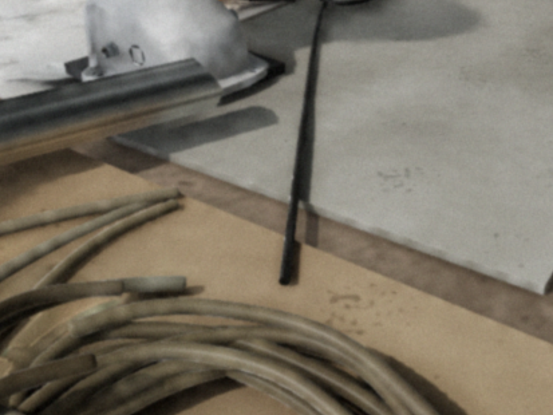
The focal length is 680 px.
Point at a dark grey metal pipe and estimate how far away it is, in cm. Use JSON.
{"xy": [20, 138], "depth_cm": 56.3}
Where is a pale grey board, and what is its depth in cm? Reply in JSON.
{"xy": [418, 158], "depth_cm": 63.7}
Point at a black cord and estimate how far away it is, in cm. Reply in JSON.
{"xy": [299, 157], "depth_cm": 61.7}
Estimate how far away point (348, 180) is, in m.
0.603
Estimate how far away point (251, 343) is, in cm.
38.7
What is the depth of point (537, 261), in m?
0.500
